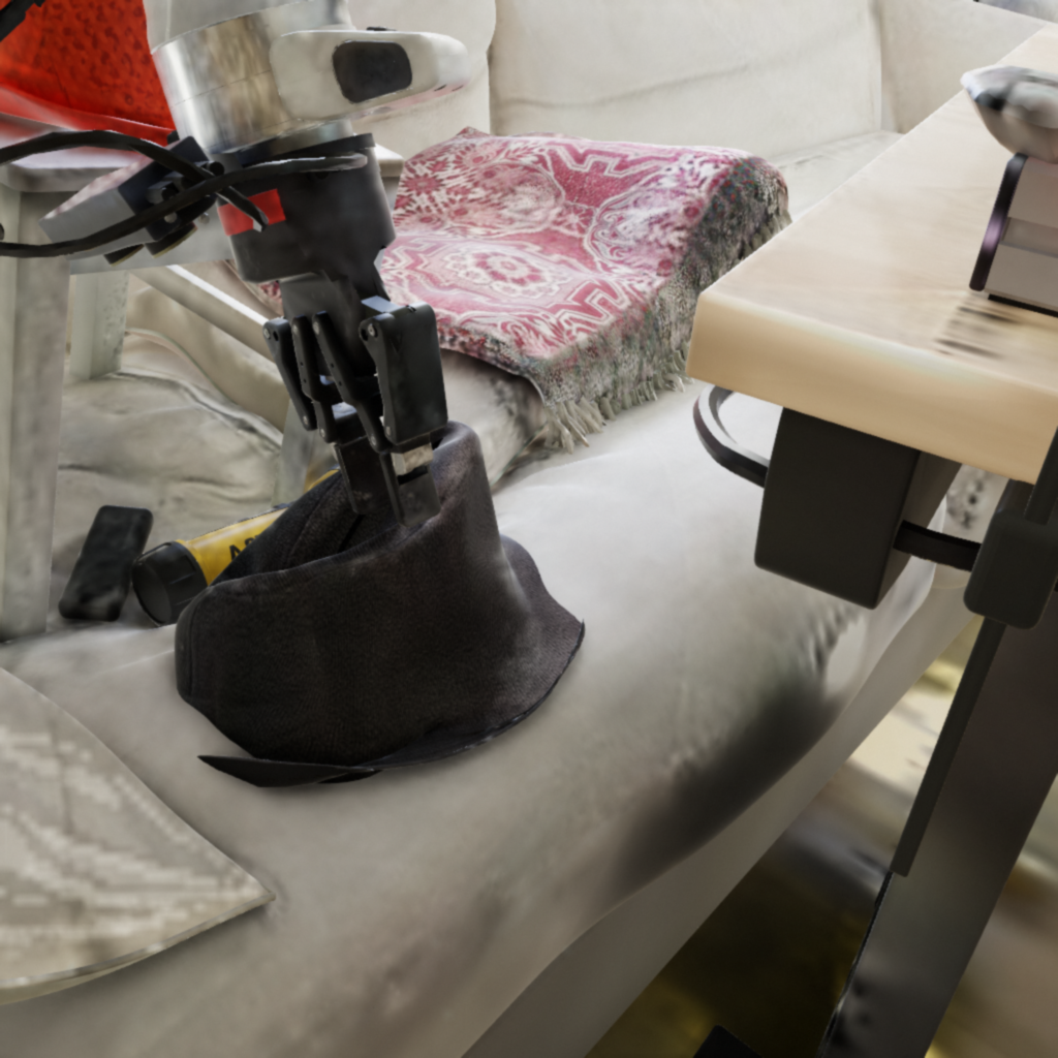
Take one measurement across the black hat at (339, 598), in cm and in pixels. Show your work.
Actual size ≈ 16.2 cm
Endpoints: (287, 508), (432, 761)
Apparent size = √((432 - 287)² + (761 - 508)²) = 292 px
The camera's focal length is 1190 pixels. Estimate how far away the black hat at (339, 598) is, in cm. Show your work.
Depth = focal length × actual size / apparent size = 1190 × 16.2 / 292 = 66.0 cm
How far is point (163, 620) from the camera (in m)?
0.735
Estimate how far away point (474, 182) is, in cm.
112.0
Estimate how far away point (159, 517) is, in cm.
84.1
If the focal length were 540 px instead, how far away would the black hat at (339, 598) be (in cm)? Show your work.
Depth = focal length × actual size / apparent size = 540 × 16.2 / 292 = 30.0 cm
